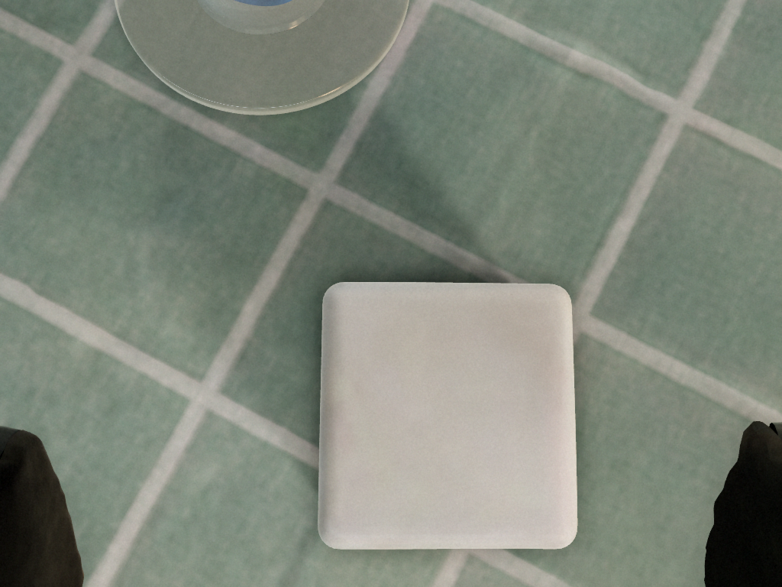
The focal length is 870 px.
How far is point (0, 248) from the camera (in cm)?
14.2
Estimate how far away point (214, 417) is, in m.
0.137
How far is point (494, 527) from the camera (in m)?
0.108
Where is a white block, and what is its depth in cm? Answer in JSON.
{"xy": [402, 381], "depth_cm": 11.0}
